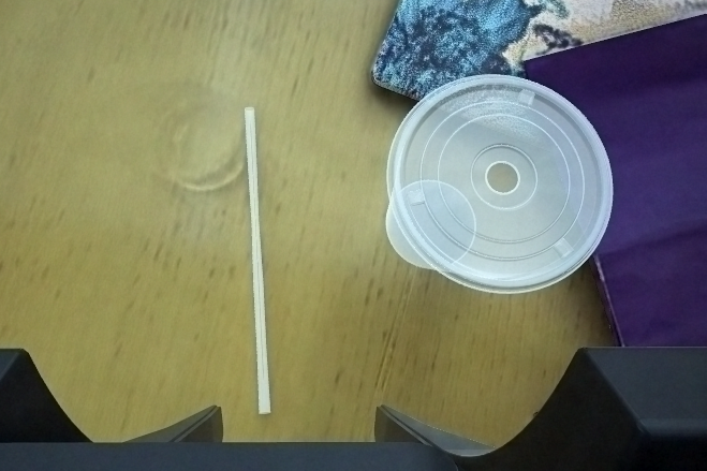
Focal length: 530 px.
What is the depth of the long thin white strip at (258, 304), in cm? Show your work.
Actual size ~ 19.7 cm
Edges: (250, 107), (264, 414)
Apparent size = sqrt((264 - 250)**2 + (414 - 107)**2) = 307 px
Distance from the camera = focal length * actual size / apparent size = 530 * 19.7 / 307 = 34.0 cm
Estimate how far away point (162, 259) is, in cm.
34.3
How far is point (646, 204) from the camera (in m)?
0.326
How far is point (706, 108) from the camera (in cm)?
33.6
